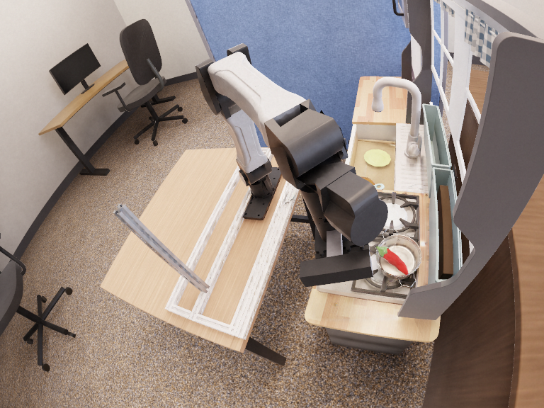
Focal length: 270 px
> Out of the point at [450, 222] and the silver metal pot at [411, 255], which one is the farther away?
silver metal pot at [411, 255]
> The silver metal pot at [411, 255] from the red pepper at [391, 258], distance, in inches? Just the number.
2.5
> In three-dimensional space, how far apart are the point at [144, 228] and the faucet at [389, 81], in inches? Just the number.
25.9
> Please identify which of the yellow green plate at [375, 158] and the red pepper at [391, 258] is nearest the camera.
red pepper
> Work out how far the faucet at [389, 81] is from the camera's viewpoint. Use inches. Just the number.
23.8
> Taking depth into account, what's the distance between the yellow green plate at [375, 158] and the point at [91, 321], in inches? Just the number.
69.0
> What is the distance between the point at [434, 137] and the point at [246, 300], measured point to point, in inches? Just the number.
26.1
